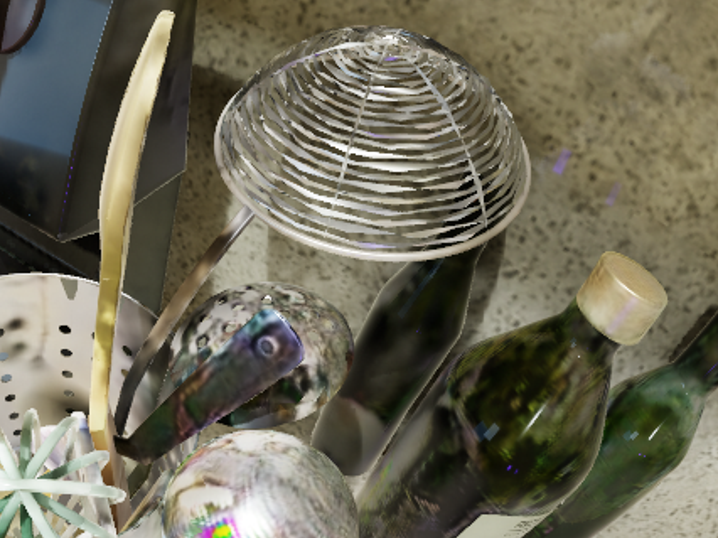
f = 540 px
The vector from the tan capped green bottle near column 482, row 484 to the wire skimmer near column 418, row 49 has a length of 18.2 cm.
From where the picture was taken, the tan capped green bottle near column 482, row 484 is about 21.8 cm away.
Looking at the pale green whisk near column 31, row 481 and the wooden salad fork near column 115, row 228, the one further back is the wooden salad fork.
From the camera's viewpoint, the closer of the spot at column 513, row 252 and the spot at column 117, row 506 is the spot at column 117, row 506.
From the viewpoint of this photo, the dark flat utensil handle near column 191, row 408 is 15.3 cm away.
The wire skimmer near column 418, row 49 appears at a camera distance of 19.5 cm.
The spot at column 319, row 311 sits 18.7 cm from the camera.
The vector from the pale green whisk near column 31, row 481 to the dark flat utensil handle near column 191, row 408 has a length of 7.6 cm.
